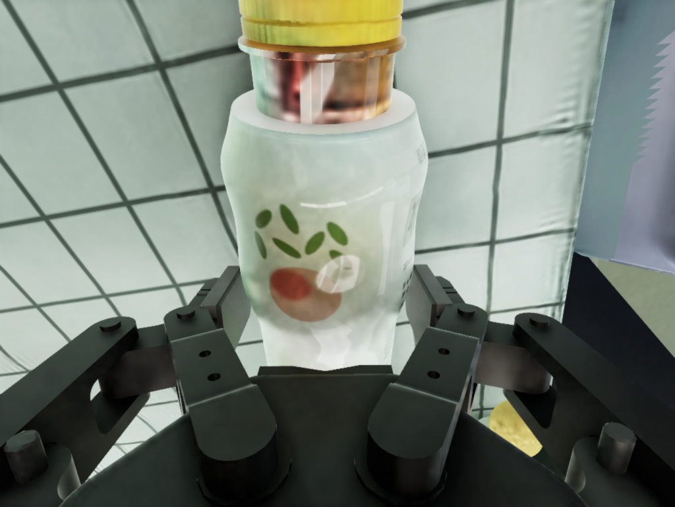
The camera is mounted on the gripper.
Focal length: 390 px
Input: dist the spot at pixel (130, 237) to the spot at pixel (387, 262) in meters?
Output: 0.120
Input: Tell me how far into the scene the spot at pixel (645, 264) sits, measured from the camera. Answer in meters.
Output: 0.384
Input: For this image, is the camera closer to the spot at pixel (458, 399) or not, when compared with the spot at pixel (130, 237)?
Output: Yes
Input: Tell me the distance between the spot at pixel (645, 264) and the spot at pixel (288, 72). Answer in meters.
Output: 0.438
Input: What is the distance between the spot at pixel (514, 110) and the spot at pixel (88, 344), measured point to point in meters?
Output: 0.149
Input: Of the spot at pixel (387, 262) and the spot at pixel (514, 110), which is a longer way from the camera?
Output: spot at pixel (514, 110)
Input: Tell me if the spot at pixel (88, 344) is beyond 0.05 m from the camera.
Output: Yes
